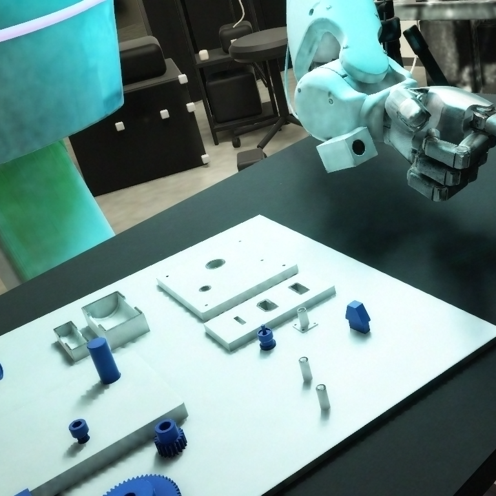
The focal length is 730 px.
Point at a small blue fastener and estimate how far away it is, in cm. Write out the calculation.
Location: (77, 426)
Edge pixels: (74, 420), (85, 442)
Span in pixels = √((85 − 74)² + (442 − 420)²) = 25 px
Physical span ≈ 1.8 cm
Distance = focal length × physical span / span in pixels = 730 × 1.8 / 25 = 52.6 cm
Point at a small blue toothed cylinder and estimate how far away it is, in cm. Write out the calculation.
Location: (171, 445)
Edge pixels: (162, 420), (175, 453)
Span in pixels = √((175 − 162)² + (453 − 420)²) = 35 px
Physical span ≈ 2.6 cm
Distance = focal length × physical span / span in pixels = 730 × 2.6 / 35 = 54.2 cm
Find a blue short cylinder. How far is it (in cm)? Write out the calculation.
Location: (263, 338)
Edge pixels: (263, 324), (269, 350)
Span in pixels = √((269 − 263)² + (350 − 324)²) = 27 px
Physical span ≈ 2.4 cm
Distance = focal length × physical span / span in pixels = 730 × 2.4 / 27 = 64.9 cm
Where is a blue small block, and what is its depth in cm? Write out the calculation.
Location: (359, 319)
Edge pixels: (350, 303), (365, 333)
Span in pixels = √((365 − 350)² + (333 − 303)²) = 34 px
Physical span ≈ 2.9 cm
Distance = focal length × physical span / span in pixels = 730 × 2.9 / 34 = 62.3 cm
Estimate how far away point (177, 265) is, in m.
0.797
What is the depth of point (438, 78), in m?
1.244
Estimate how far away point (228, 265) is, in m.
0.755
